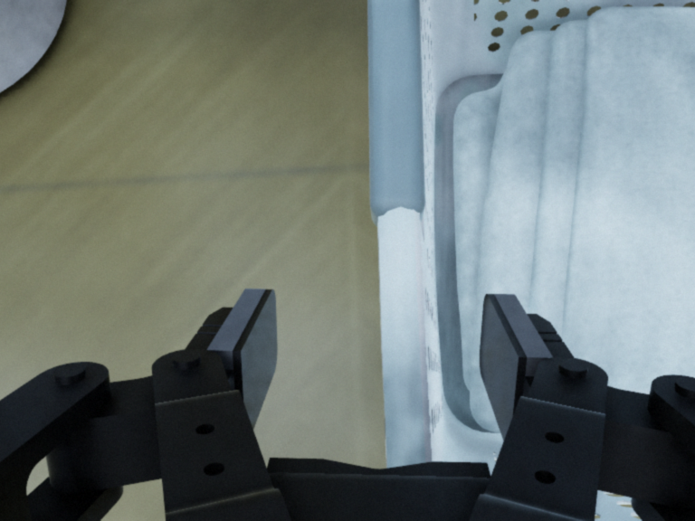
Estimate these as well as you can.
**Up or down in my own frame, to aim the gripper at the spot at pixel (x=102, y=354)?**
Shift down.

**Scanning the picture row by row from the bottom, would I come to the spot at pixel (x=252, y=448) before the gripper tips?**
Yes.

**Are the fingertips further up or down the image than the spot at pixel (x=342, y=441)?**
The fingertips are further up in the image.

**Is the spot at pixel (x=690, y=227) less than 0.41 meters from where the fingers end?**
Yes

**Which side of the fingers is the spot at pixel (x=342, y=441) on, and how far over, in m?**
0.019 meters to the left, more or less.

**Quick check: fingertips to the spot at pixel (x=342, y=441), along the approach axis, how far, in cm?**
Around 13.9 centimeters to go.

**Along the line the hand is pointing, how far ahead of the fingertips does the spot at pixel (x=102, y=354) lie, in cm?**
Roughly 16.3 centimeters.

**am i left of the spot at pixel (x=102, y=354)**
No

